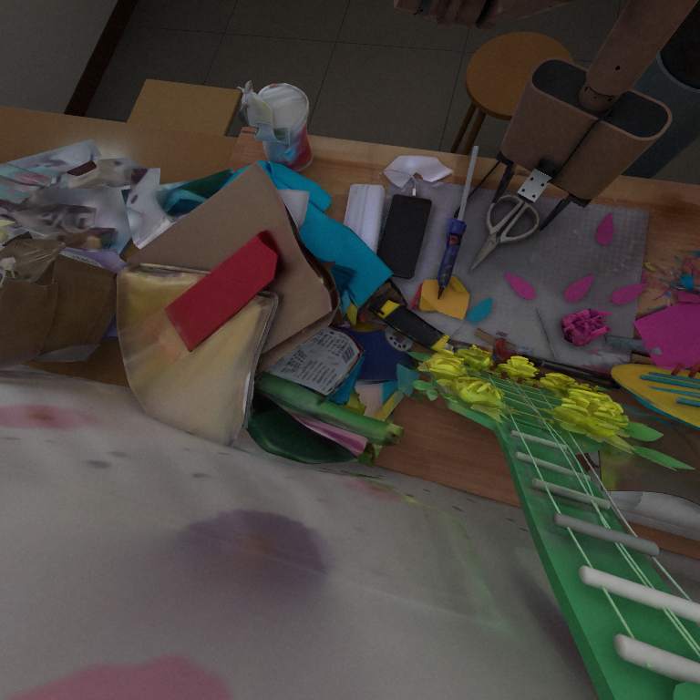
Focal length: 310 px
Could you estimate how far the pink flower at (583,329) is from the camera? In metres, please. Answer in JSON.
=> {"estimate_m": 0.478}
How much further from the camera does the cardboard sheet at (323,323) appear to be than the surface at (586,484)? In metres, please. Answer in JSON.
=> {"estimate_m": 0.182}
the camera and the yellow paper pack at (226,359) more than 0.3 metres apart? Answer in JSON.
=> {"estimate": true}
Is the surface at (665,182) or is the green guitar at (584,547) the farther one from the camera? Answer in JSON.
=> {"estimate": "surface at (665,182)"}
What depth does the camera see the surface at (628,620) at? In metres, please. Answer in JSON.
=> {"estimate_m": 0.132}
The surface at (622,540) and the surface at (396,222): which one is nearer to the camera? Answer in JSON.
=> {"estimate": "surface at (622,540)"}
